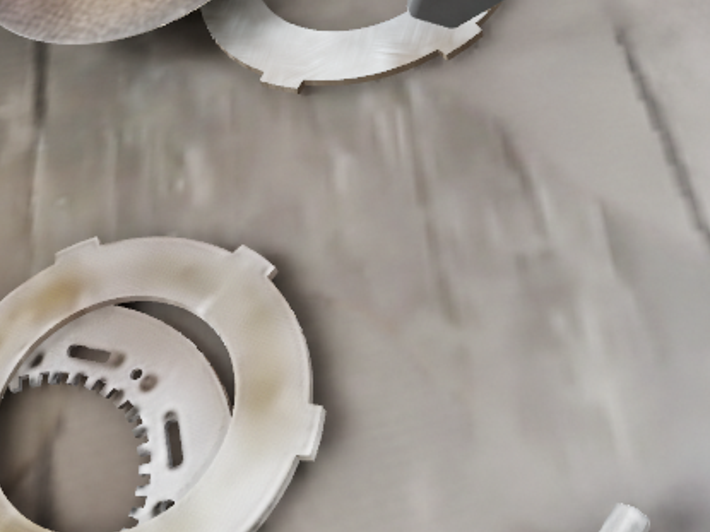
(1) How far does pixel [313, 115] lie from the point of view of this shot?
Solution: Roughly 0.321 metres
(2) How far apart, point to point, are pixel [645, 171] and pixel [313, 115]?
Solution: Roughly 0.088 metres
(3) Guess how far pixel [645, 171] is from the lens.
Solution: Roughly 0.287 metres
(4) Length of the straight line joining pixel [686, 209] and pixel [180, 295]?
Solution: Roughly 0.120 metres
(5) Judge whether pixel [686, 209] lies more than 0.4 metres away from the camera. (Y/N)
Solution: N
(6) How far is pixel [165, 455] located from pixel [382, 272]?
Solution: Roughly 0.066 metres
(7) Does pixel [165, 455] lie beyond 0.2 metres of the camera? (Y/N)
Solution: Y
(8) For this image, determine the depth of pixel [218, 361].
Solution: Roughly 0.286 metres
